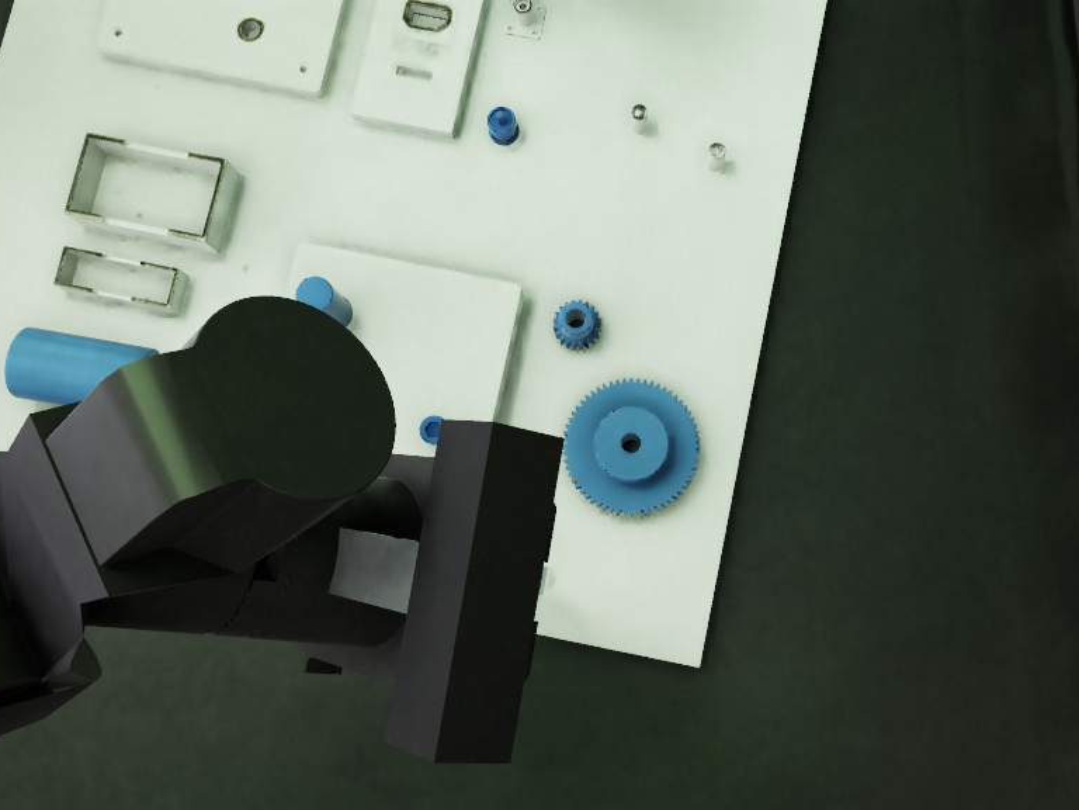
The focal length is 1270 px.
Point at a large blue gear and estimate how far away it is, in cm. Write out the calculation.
Position in the image: (656, 457)
Edge pixels: (567, 472), (692, 422)
Size in pixels = sqrt((692 - 567)^2 + (472 - 422)^2) = 135 px
Real size ≈ 6.0 cm
Distance from the camera = focal length * real size / size in pixels = 1270 * 6.0 / 135 = 56.4 cm
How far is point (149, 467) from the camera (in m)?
0.29
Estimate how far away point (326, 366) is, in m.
0.33
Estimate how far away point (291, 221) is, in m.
0.59
